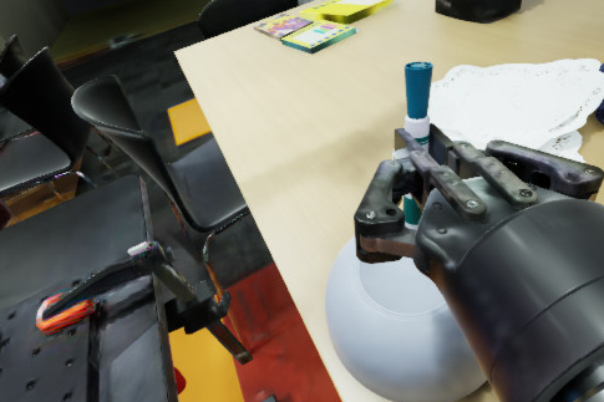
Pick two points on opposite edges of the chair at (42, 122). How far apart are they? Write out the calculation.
Real size ≈ 50.9 cm
Endpoints: (38, 185), (48, 48)
Apparent size = √((48 − 38)² + (185 − 48)²) = 137 px
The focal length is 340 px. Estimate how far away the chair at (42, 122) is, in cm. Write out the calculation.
Depth = focal length × real size ÷ apparent size = 340 × 50.9 ÷ 137 = 126.3 cm
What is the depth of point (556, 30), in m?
0.710
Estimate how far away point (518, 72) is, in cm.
60.7
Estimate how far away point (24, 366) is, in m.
0.247
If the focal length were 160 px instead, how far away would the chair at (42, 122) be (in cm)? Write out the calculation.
Depth = focal length × real size ÷ apparent size = 160 × 50.9 ÷ 137 = 59.4 cm
